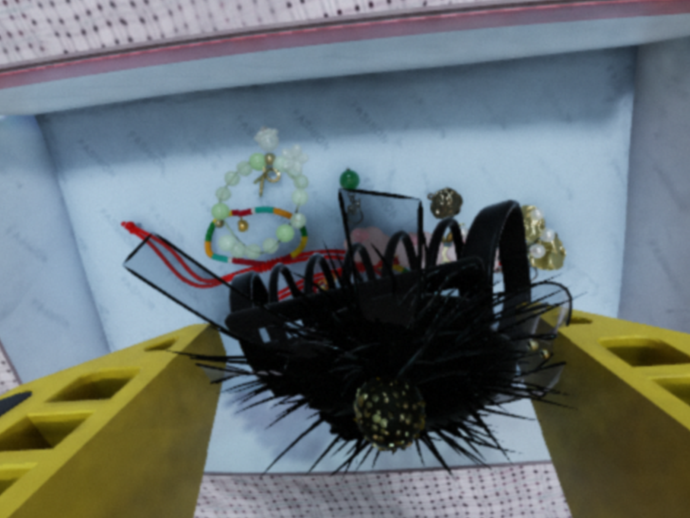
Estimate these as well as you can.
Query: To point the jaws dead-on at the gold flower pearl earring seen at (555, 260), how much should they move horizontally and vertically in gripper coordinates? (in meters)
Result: right 0.089 m / down 0.028 m
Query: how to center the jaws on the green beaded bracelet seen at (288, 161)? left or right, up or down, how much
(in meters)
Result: left 0.032 m / up 0.011 m
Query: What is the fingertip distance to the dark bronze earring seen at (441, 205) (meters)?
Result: 0.091 m
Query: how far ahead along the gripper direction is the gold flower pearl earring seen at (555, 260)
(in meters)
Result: 0.067 m
